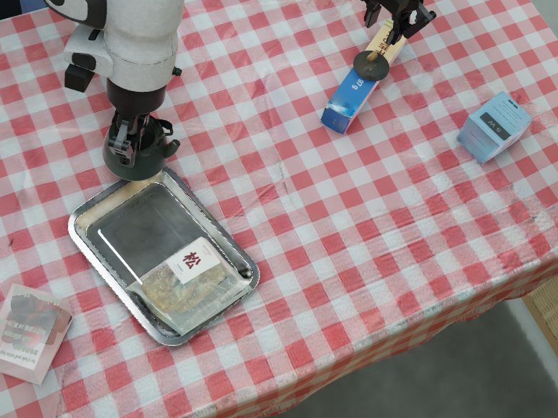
The distance between the lens and the light blue box at column 505, row 116 is 1.4 metres.
The distance between the lens and the spot at pixel column 540, row 95 is 1.5 metres.
The distance between the lens and the clear package at column 11, row 343 is 1.1 metres.
